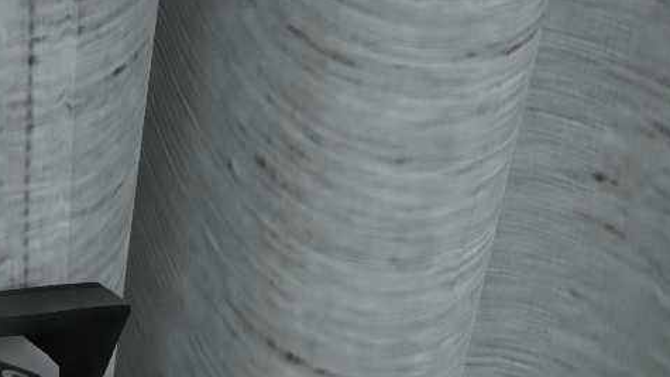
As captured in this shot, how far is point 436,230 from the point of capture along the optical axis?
16.08 inches

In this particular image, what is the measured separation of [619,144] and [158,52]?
112mm

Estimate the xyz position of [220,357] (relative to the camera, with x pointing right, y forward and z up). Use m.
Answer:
(-0.024, 0.446, -0.035)

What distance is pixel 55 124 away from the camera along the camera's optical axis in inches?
14.20

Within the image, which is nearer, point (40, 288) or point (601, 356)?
point (40, 288)

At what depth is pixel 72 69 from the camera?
13.98 inches

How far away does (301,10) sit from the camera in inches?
15.09

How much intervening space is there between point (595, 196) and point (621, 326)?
0.122 feet

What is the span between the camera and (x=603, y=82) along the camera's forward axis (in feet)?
1.598

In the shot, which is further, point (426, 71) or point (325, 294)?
point (325, 294)

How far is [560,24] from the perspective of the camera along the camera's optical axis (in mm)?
483

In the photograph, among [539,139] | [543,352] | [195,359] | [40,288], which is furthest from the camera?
[543,352]

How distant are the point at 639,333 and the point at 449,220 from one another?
0.418 ft

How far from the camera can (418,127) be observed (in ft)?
1.277

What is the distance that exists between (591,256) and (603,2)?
7.1cm

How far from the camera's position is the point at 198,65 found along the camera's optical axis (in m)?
0.425

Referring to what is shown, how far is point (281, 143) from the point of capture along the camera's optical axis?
402mm

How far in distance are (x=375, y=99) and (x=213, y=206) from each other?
0.060 m

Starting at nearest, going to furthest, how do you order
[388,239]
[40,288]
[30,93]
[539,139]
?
[40,288] < [30,93] < [388,239] < [539,139]

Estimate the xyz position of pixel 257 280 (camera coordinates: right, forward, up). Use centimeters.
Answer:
(-1.5, 42.5, -1.8)

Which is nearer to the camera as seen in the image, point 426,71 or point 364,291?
point 426,71

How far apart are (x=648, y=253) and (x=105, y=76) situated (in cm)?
18.6

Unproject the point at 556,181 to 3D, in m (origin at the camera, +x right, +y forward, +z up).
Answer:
(0.052, 0.509, 0.002)
